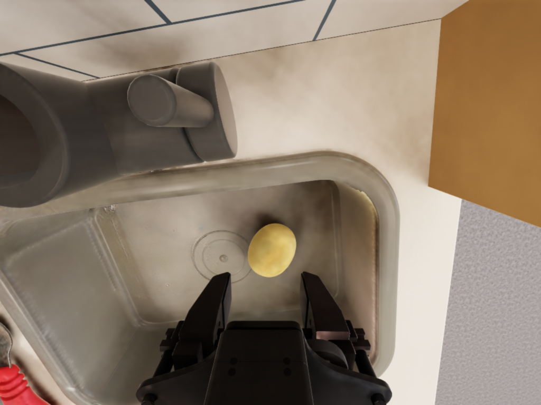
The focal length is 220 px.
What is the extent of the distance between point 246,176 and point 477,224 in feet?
3.511

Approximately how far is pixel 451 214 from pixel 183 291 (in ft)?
0.729

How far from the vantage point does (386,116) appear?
0.354 feet

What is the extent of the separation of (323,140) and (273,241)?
86mm

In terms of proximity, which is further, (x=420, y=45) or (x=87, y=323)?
(x=87, y=323)

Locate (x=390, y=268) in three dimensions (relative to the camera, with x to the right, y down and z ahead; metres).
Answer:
(0.070, 0.039, 0.129)

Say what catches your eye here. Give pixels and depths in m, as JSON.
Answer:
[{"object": "yellow potato", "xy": [272, 248], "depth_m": 0.166}, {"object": "tap lever", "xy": [157, 100], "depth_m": 0.034}]

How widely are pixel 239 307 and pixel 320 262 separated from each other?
0.308ft

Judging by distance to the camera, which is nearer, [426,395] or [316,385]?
[316,385]

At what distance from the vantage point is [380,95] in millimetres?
105

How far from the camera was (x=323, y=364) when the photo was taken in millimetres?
83

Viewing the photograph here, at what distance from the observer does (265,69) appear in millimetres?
101

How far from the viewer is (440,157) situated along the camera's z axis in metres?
0.107

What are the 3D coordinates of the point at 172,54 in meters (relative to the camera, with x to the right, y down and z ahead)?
(-0.039, -0.059, 0.088)

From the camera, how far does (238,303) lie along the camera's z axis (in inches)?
8.62

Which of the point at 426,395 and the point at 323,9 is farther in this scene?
the point at 426,395

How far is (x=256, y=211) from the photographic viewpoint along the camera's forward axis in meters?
0.188

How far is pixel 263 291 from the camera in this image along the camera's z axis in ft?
0.704
